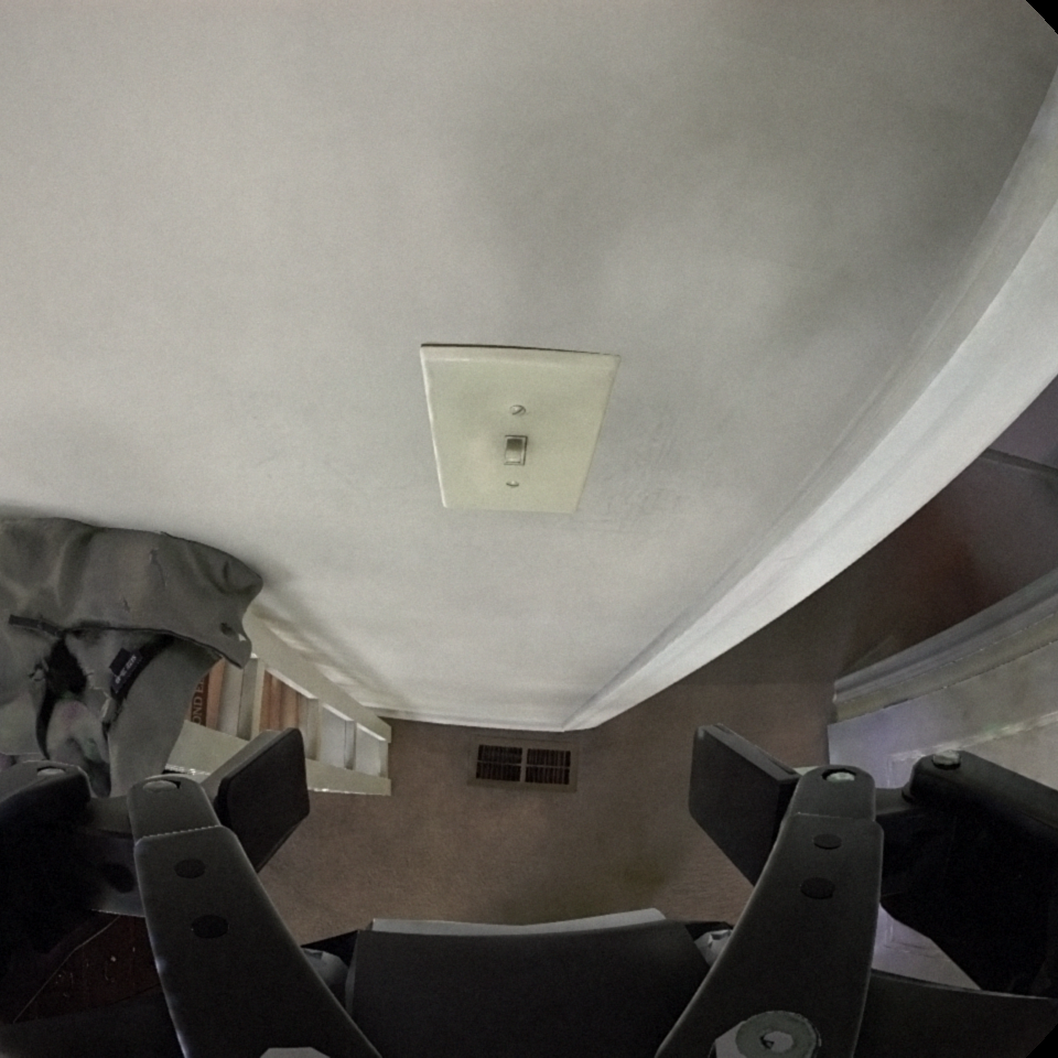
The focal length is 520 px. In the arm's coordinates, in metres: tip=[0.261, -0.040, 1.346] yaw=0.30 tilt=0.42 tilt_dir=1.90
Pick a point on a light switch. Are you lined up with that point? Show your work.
Light switch: pixel (489, 389)
Where the gripper would land: (496, 776)
Gap right in the image ~ -0.003 m
Gap up in the image ~ 0.137 m
Image right, in the arm's axes = (cos(yaw), sin(yaw)) = (cos(0.30), sin(0.30)) = (0.955, 0.296)
Image up, in the arm's axes = (-sin(yaw), cos(yaw)) = (-0.296, 0.955)
Move = gap right * image right + gap up * image up = -0.003 * (0.955, 0.296) + 0.137 * (-0.296, 0.955) = (-0.043, 0.130) m
Target = tip + move = (0.261, -0.040) + (-0.043, 0.130) = (0.218, 0.090) m
Length of the move = sqrt((-0.043)**2 + 0.130**2) = 0.137 m
Lined up (within 0.02 m)? 0.137 >= 0.02, so no
